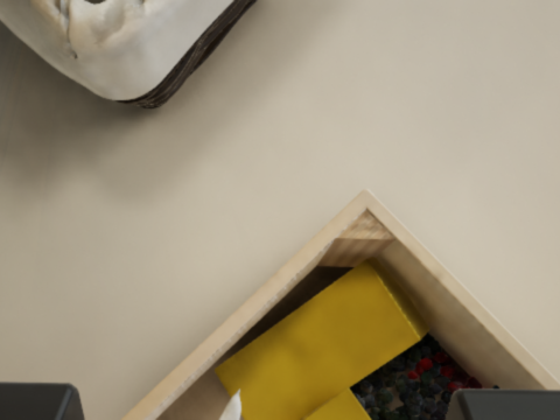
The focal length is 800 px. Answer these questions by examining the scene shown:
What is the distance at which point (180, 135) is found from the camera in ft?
0.960

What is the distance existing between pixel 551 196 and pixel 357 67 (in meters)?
0.085

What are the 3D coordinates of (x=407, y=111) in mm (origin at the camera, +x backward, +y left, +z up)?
(-299, -48, 37)

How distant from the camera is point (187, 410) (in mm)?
264

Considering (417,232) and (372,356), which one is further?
(417,232)

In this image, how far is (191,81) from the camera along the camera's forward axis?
0.977ft

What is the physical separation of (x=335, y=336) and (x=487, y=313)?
0.172 feet

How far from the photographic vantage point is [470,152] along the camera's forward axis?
29.7 centimetres

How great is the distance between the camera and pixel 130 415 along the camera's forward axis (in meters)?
0.209

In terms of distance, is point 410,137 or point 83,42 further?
point 410,137

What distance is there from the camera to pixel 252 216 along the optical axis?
0.287 m

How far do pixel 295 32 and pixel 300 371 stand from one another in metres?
0.129

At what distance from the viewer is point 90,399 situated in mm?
270

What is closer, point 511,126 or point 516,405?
point 516,405

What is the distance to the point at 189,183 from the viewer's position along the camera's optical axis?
28.9 centimetres

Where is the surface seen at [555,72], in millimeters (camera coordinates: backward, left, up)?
(-305, -104, 52)

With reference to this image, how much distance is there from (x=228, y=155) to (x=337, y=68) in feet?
0.176
